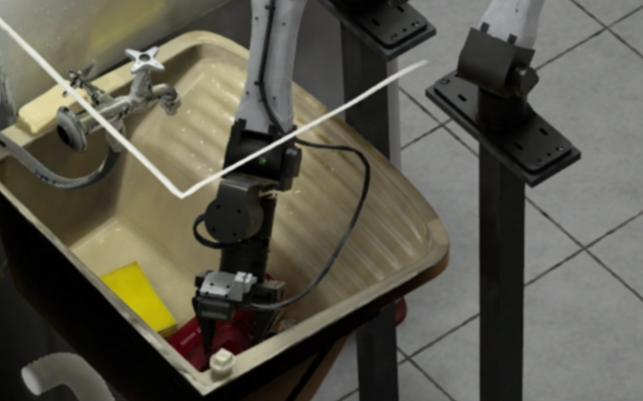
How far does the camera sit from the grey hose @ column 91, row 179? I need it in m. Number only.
3.91
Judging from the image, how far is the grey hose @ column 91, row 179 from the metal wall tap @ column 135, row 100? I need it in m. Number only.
0.14
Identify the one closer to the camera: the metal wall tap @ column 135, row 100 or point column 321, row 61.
metal wall tap @ column 135, row 100
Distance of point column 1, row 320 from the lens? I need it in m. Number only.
4.66
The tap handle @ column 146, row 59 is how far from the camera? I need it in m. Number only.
3.79
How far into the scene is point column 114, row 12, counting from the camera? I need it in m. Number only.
4.22
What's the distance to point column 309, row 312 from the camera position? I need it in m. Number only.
4.08
